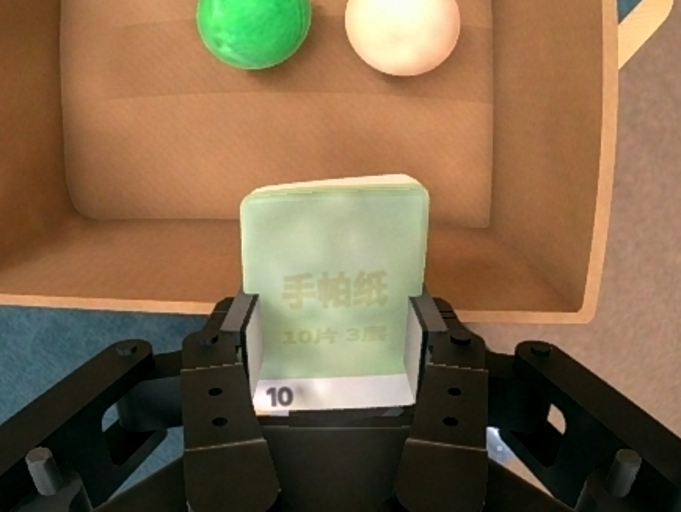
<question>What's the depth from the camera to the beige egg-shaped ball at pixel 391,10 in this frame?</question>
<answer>Depth: 22.2 centimetres.</answer>
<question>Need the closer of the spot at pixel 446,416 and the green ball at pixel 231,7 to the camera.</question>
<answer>It looks like the spot at pixel 446,416 is nearer.</answer>
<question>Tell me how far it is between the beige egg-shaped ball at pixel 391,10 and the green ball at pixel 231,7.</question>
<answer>It comes to 7.8 centimetres.</answer>
